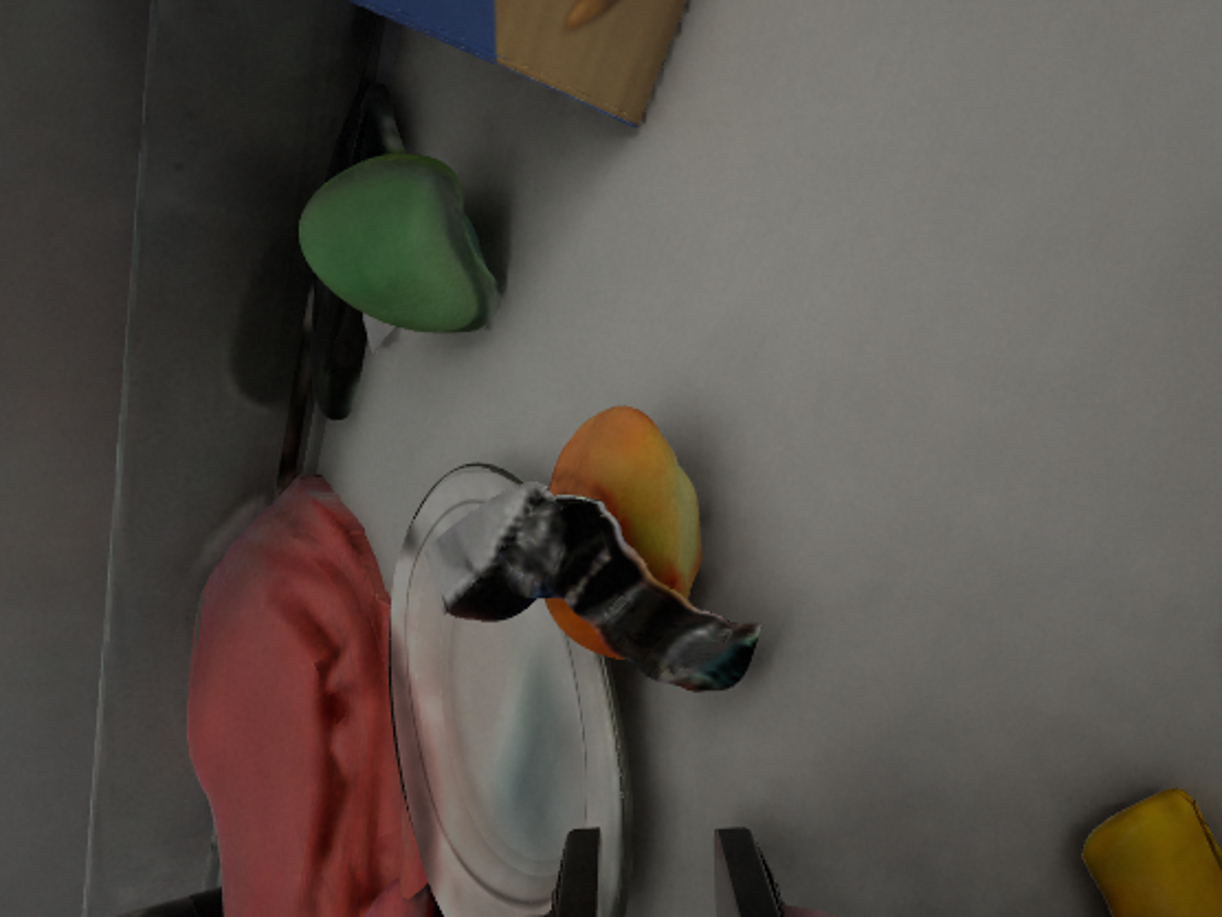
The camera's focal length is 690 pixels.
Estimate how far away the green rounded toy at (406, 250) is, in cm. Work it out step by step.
Real span ~ 5.8 cm
Endpoints: (323, 283), (472, 225)
Apparent span = sqrt((472 - 323)**2 + (283 - 225)**2) = 160 px
Distance from the camera = focal length * real span / apparent span = 690 * 5.8 / 160 = 25.0 cm
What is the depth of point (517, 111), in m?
0.253
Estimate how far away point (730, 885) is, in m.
0.118
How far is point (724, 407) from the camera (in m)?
0.168
